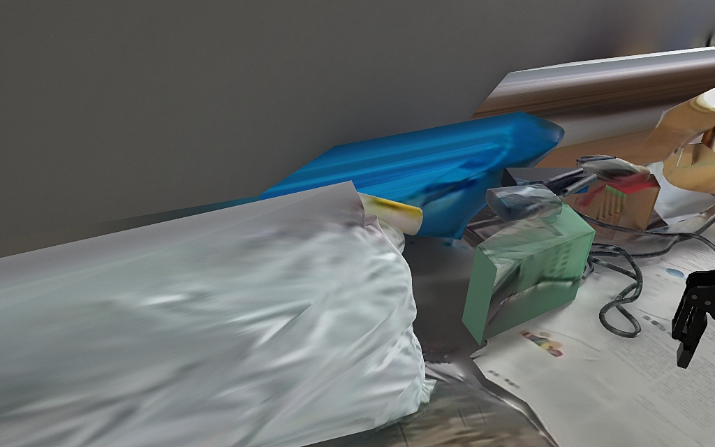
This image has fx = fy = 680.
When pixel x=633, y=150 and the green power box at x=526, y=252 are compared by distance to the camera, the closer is the green power box at x=526, y=252.
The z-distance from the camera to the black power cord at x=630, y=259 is 782mm.
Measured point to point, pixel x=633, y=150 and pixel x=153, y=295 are 631mm apart.
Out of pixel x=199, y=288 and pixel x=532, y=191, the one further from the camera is pixel x=532, y=191.
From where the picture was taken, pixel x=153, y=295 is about 490mm away.
